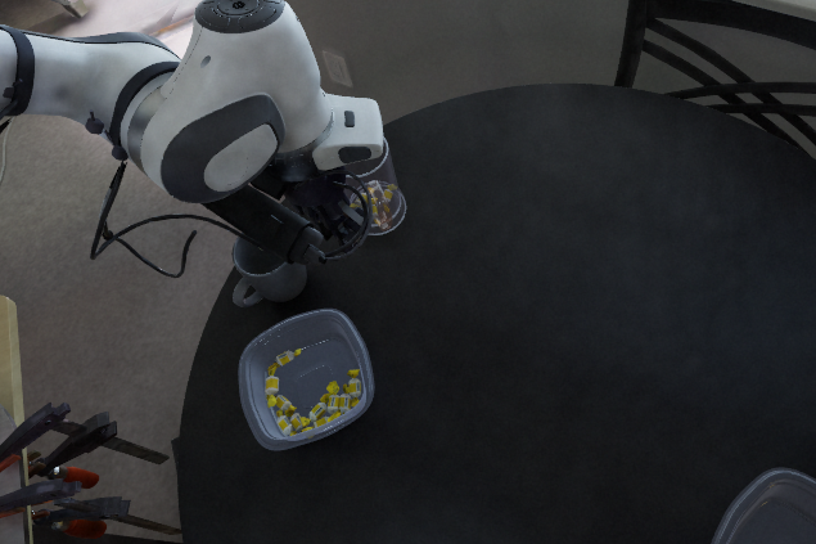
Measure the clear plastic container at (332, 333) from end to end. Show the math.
Physical size ≈ 17.8 cm
Edges: (240, 399), (369, 356)
Size in pixels = sqrt((369 - 240)^2 + (399 - 356)^2) = 136 px
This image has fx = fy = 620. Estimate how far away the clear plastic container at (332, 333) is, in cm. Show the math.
Distance = focal length * physical size / size in pixels = 620 * 17.8 / 136 = 81.1 cm
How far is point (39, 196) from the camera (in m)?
2.090
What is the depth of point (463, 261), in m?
0.945
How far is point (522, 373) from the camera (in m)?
0.848
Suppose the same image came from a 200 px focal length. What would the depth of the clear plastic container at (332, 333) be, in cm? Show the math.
Distance = focal length * physical size / size in pixels = 200 * 17.8 / 136 = 26.2 cm
